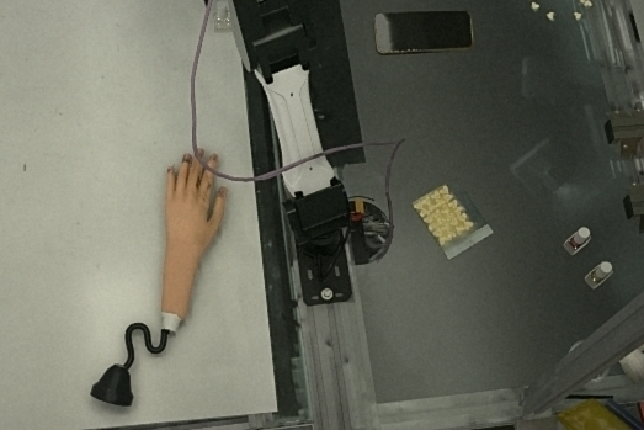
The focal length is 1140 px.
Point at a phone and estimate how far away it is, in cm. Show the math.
Pixel: (436, 25)
Opposite edges: (374, 34), (472, 30)
Apparent span = sqrt((472 - 374)^2 + (34 - 30)^2) = 98 px
Actual span: about 15.4 cm
Depth = focal length * actual span / apparent span = 1140 * 15.4 / 98 = 179.1 cm
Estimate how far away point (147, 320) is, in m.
1.637
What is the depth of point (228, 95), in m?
1.769
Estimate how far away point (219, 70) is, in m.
1.785
